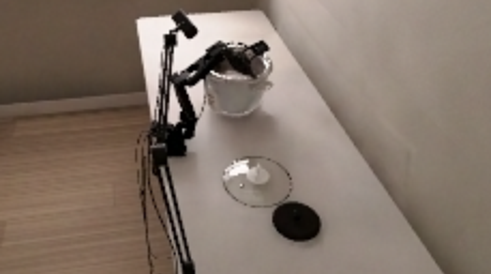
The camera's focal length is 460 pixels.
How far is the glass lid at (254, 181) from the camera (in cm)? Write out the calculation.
Actual span ≈ 19.1 cm
Opposite edges: (222, 181), (291, 181)
Span in the image = 291 - 222 = 69 px
Distance = focal length × actual span / span in the image = 460 × 19.1 / 69 = 127.3 cm
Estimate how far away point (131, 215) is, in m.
2.132
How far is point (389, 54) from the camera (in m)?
1.288
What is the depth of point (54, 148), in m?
2.506
